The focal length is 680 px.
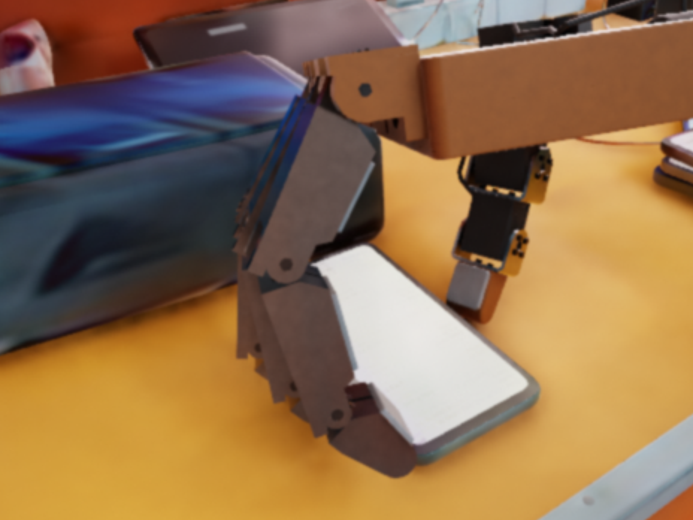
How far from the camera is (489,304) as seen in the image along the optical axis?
0.388 meters

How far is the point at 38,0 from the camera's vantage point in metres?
0.652

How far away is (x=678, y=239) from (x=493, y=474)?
0.240 m

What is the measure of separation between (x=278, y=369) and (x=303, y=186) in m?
0.093

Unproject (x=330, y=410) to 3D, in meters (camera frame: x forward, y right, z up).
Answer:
(0.260, -0.006, -0.057)

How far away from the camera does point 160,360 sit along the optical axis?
39.5 centimetres

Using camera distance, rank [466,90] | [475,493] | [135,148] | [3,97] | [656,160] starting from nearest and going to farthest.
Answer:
[466,90]
[475,493]
[135,148]
[3,97]
[656,160]

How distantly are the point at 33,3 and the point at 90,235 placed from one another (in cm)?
39.3

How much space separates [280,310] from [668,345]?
24.0 cm

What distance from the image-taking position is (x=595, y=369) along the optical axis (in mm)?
362

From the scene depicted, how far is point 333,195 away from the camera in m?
0.239

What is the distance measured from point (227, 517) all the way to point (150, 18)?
1.866 ft

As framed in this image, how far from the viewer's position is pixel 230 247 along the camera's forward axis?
42.1 cm

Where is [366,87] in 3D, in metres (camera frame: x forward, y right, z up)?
(0.232, 0.007, 0.060)

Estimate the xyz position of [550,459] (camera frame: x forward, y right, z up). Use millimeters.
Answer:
(317, 95, -93)

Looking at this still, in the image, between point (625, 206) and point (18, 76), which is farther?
point (18, 76)

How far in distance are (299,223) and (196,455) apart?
156mm

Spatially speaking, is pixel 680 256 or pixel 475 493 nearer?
pixel 475 493

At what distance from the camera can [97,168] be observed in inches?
15.41

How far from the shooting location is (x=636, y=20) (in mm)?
866

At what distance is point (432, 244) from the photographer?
472mm

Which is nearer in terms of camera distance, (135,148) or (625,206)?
(135,148)

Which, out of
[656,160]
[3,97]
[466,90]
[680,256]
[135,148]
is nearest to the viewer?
[466,90]
